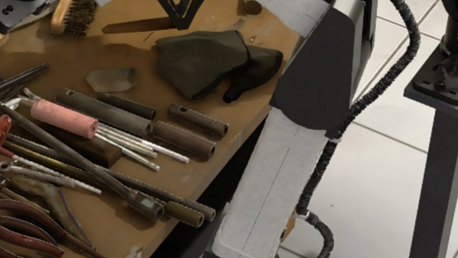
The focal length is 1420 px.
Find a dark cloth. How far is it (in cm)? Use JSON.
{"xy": [196, 50], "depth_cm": 173.6}
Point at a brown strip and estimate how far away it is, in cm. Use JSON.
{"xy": [112, 28], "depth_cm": 171.3}
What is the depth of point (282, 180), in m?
1.231
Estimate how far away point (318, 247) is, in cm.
213.5
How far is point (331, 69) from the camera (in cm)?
112.3
